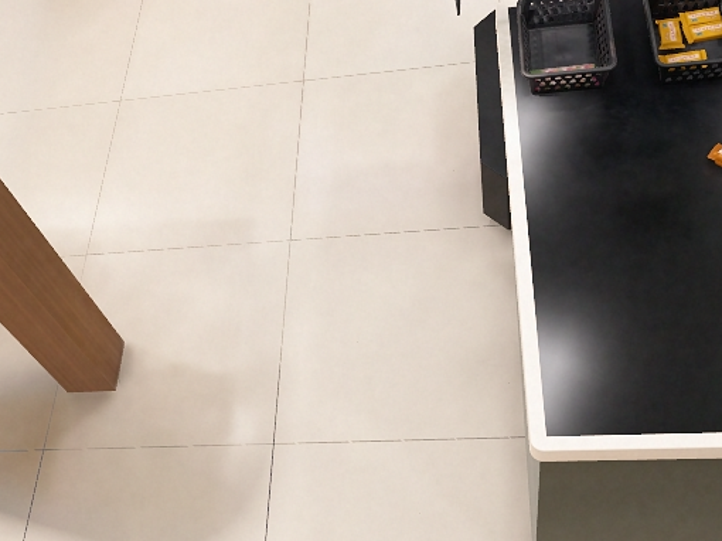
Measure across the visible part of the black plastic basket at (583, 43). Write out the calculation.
Actual span ~ 15.5 cm
Edge pixels: (519, 45), (614, 37)
Span in the image = sqrt((614 - 519)**2 + (45 - 37)**2) = 95 px
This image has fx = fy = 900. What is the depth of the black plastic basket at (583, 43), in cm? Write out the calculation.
Distance = focal length * actual span / span in the image = 900 * 15.5 / 95 = 146.8 cm
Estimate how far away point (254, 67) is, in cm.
292.3
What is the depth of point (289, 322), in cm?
240.1
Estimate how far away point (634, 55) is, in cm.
157.1
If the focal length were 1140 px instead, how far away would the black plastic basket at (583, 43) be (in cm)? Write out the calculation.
Distance = focal length * actual span / span in the image = 1140 * 15.5 / 95 = 186.0 cm
